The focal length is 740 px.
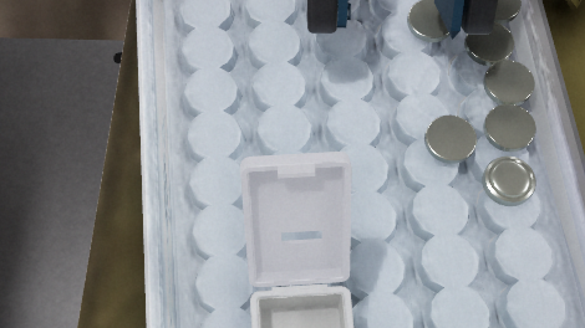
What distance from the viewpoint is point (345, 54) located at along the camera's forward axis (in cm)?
17.8

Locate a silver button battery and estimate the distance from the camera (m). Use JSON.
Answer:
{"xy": [453, 138], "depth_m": 0.165}

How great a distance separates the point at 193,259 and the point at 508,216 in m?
0.069

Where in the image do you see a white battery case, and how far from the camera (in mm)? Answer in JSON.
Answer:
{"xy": [300, 327], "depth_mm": 143}

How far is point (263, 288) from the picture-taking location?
15.8 centimetres

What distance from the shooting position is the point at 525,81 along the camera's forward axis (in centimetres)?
17.2

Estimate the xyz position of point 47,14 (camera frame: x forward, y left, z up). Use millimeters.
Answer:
(1048, 344, 210)

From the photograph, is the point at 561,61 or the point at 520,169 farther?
the point at 561,61

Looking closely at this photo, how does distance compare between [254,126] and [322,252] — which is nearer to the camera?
[322,252]

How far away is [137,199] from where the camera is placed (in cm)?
17.8

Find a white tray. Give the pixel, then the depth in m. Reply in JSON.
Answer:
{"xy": [574, 246], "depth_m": 0.160}

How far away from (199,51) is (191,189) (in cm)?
3.5

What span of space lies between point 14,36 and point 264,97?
37.63 inches

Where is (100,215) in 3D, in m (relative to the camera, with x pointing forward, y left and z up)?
(0.177, 0.046, -0.012)

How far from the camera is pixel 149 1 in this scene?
0.178m

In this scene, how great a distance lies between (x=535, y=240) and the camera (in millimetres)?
159

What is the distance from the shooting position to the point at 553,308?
15.3 cm

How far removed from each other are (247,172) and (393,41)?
0.234ft

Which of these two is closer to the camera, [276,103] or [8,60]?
[276,103]

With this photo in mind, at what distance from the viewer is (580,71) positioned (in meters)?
0.189
